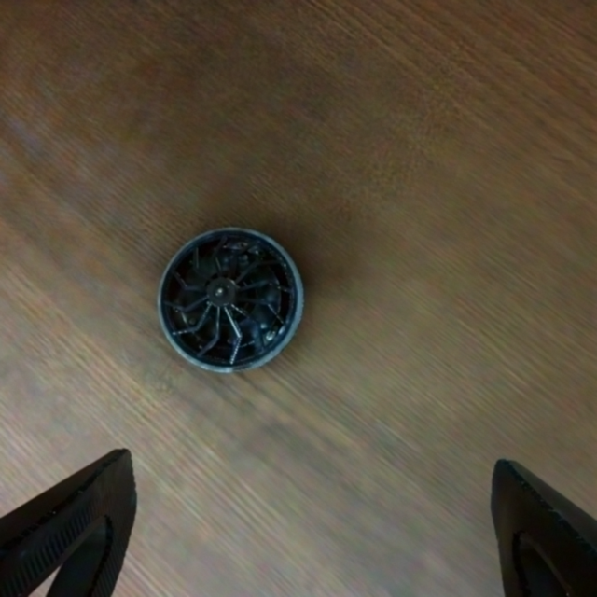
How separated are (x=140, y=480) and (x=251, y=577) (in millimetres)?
55

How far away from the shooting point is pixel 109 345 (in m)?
0.168

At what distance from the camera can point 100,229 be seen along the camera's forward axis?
0.576 ft

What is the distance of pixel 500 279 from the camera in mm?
165

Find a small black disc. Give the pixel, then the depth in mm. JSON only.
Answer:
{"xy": [229, 308], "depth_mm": 135}

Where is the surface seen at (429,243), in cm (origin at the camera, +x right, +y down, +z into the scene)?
(5.4, -2.2, 16.8)

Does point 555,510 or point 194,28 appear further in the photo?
point 194,28

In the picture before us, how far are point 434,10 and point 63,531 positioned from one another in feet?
0.738

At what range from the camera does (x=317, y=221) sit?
0.564ft

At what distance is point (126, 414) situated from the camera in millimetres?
164

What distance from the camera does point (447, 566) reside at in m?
0.151

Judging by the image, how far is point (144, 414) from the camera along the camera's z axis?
0.537 feet

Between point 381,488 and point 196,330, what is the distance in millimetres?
91

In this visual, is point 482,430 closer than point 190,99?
Yes

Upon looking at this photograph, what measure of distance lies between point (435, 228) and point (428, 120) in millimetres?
47

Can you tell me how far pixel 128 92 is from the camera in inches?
7.26

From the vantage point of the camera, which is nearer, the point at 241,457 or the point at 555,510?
the point at 555,510

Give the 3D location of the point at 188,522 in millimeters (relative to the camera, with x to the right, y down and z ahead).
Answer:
(-42, 85, 157)
